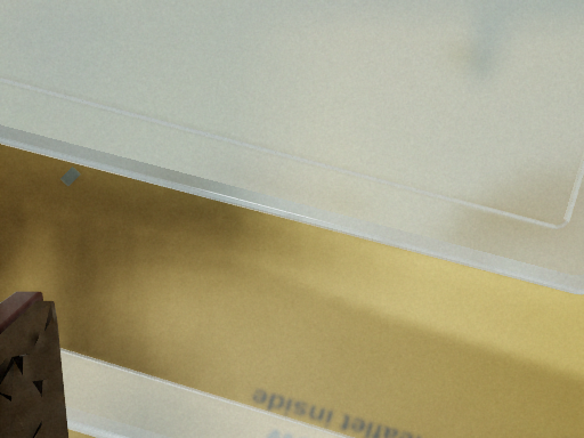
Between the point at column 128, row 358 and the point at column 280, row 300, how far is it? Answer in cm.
5.5 cm

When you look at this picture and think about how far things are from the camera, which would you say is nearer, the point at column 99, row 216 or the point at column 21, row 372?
the point at column 21, row 372

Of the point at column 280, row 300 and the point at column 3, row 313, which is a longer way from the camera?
the point at column 280, row 300

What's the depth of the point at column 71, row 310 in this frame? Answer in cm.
20.1 cm

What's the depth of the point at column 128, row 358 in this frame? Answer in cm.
20.3 cm

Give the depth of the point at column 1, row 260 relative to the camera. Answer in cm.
19.9 cm

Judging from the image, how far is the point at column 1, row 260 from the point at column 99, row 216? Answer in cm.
3.6 cm

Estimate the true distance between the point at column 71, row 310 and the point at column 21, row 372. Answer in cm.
14.0 cm

